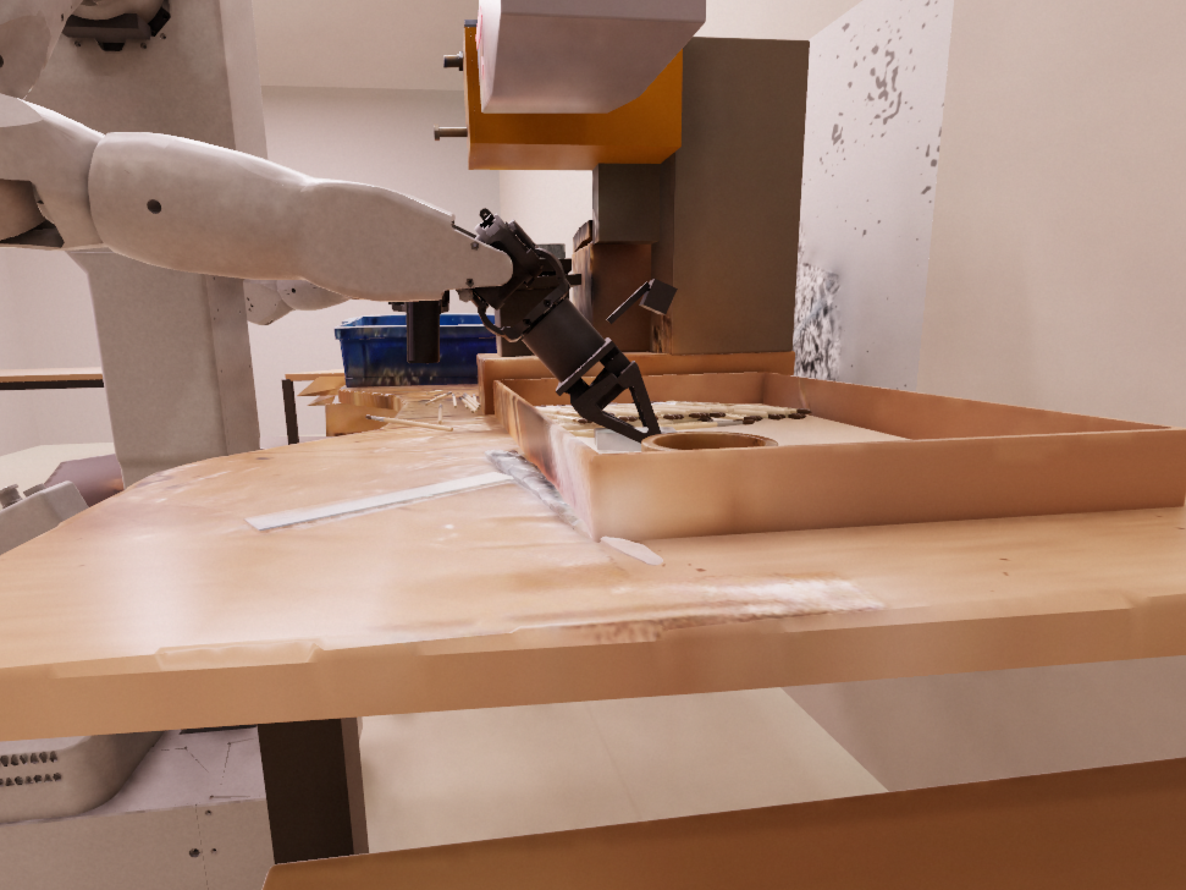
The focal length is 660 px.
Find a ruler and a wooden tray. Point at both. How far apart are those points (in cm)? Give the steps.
Ruler: pixel (279, 521), depth ≈ 42.8 cm
Wooden tray: pixel (1022, 462), depth ≈ 40.3 cm
Offset in the image plane ≈ 46.6 cm
Depth offset = 42.8 − 40.3 = 2.5 cm
Total distance = √(offset in the image plane² + depth offset²) = √(46.6² + 2.5²) = 46.7 cm
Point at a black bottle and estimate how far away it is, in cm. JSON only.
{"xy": [422, 336], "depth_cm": 101.0}
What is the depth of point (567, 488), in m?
0.444
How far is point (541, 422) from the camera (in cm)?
53.1
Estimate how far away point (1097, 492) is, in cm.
41.4
